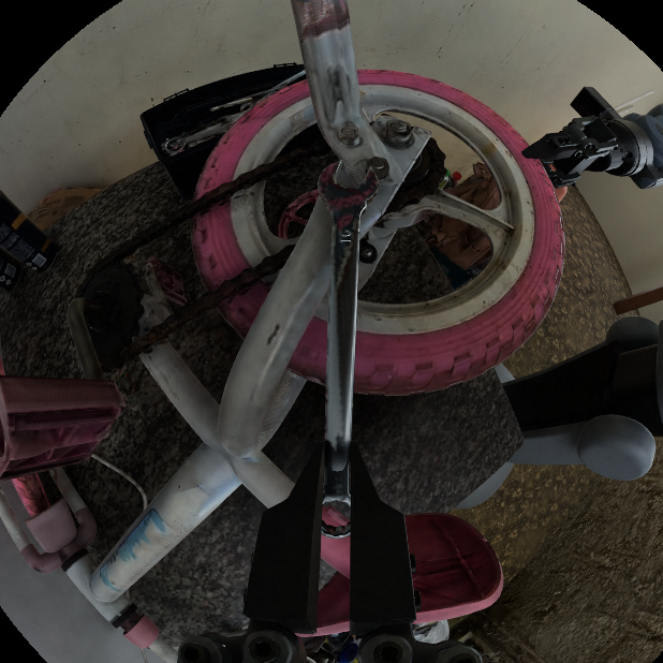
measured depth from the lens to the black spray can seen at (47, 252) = 278 millimetres
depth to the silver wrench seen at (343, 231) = 102 millimetres
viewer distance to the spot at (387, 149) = 135 millimetres
